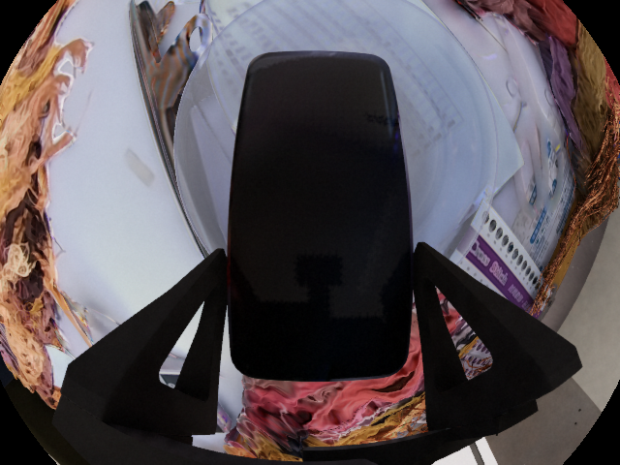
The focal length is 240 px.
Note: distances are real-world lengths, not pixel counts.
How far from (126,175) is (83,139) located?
3.67 inches

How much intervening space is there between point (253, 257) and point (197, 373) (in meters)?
0.054

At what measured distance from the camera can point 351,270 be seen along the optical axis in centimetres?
9.6

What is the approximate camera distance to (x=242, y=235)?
0.320 ft

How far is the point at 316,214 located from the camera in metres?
0.098

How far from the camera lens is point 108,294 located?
0.215m

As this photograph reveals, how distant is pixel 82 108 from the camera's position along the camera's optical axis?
0.154 meters

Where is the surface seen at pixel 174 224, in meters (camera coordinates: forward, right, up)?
(0.188, -0.121, 0.007)

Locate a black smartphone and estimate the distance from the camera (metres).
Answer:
(296,162), 0.101 metres

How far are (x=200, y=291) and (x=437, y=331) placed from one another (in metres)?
0.090

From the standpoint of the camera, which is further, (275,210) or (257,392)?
(257,392)

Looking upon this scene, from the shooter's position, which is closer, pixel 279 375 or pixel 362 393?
pixel 279 375

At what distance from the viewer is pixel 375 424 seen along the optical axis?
0.223 metres

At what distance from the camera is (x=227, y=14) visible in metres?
0.127

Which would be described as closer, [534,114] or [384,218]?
[384,218]

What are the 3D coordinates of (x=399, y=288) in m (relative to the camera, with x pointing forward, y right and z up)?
(0.095, 0.038, -0.024)

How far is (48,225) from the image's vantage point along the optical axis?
190mm

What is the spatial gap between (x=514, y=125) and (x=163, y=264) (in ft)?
1.225
